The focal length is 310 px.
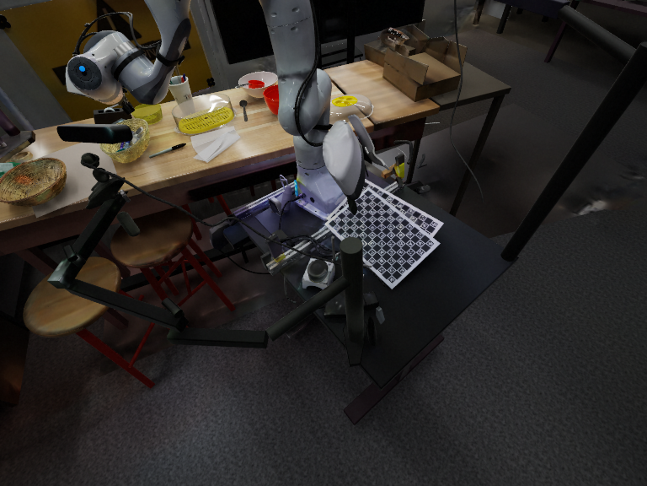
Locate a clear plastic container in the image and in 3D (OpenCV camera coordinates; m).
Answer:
(213,105), at (-0.448, -0.561, 1.244)

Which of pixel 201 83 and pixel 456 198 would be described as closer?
pixel 456 198

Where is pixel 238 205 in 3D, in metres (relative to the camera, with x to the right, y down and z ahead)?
(-0.658, -0.291, 2.372)

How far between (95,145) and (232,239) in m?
0.727

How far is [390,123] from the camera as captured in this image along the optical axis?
1.247 m

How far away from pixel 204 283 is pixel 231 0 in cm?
177.2

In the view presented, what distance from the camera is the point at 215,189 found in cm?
120.7

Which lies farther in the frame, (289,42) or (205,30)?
(205,30)

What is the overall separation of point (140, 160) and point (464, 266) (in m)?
1.183

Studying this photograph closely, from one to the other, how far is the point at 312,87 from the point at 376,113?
0.579m

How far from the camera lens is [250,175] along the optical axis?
1.219 metres

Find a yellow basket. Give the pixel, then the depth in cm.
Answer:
(142,143), 112.2 cm

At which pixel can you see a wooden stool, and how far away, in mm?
(162, 236), 1319 mm

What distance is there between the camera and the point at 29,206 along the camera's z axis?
979 millimetres

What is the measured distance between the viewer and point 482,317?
5.480 feet

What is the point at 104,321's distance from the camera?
5.872 feet

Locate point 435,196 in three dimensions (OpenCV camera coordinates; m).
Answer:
(0.850, -0.354, 2.309)

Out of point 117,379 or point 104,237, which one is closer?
point 117,379

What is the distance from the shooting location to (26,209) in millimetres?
990

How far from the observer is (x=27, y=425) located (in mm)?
1451

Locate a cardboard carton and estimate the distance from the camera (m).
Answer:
(445, 78), 1.318 m
